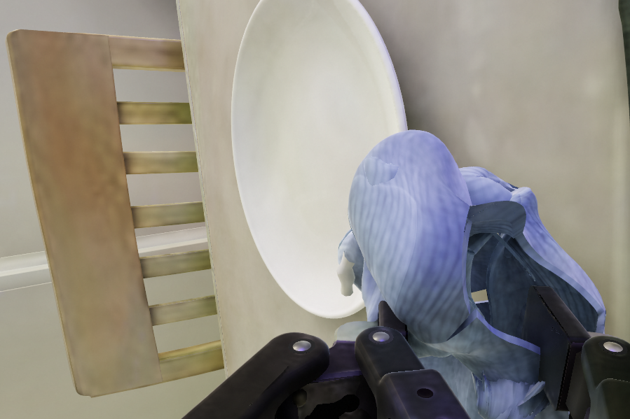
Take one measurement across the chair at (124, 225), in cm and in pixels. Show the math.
Physical size ≈ 41.6 cm
Edge pixels: (91, 33), (152, 385)
Apparent size = √((152 − 91)² + (385 − 33)²) = 357 px
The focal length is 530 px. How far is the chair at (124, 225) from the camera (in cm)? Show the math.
Depth = focal length × physical size ÷ apparent size = 530 × 41.6 ÷ 357 = 61.8 cm
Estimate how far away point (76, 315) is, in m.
0.632
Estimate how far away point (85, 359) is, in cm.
64.3
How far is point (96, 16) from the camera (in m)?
1.751
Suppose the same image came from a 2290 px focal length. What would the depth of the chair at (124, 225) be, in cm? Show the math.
Depth = focal length × physical size ÷ apparent size = 2290 × 41.6 ÷ 357 = 266.8 cm
